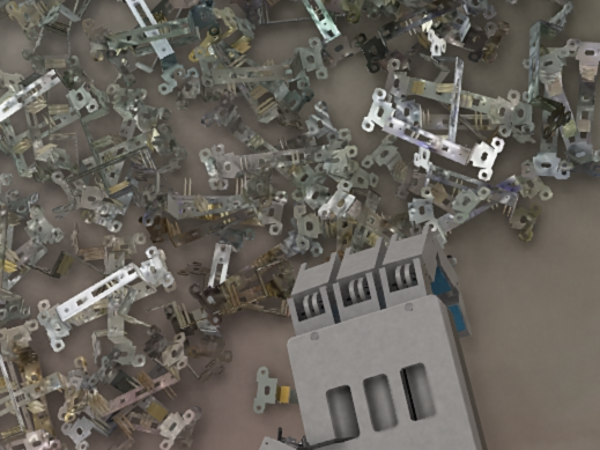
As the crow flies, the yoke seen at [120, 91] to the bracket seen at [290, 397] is 27.2 centimeters.
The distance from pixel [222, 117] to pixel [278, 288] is 14.7 centimeters.
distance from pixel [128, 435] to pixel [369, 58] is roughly 33.1 centimeters
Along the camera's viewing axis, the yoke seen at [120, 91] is 114.9 centimeters out.
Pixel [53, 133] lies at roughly 114.2 centimeters from the camera.
